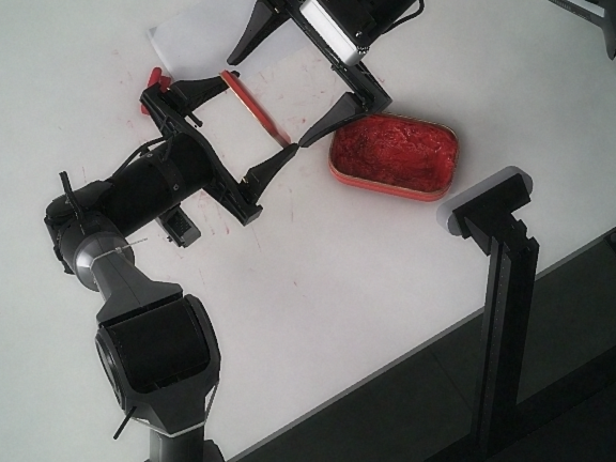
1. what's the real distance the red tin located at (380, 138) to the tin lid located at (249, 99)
1.1 ft
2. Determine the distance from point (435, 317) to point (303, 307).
0.4 ft
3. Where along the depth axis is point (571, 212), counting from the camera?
11.1 ft
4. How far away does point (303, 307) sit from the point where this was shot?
11.0 ft
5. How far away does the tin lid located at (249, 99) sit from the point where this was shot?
10.2 ft
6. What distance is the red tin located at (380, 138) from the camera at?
11.2 ft
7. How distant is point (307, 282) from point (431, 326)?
0.4 ft
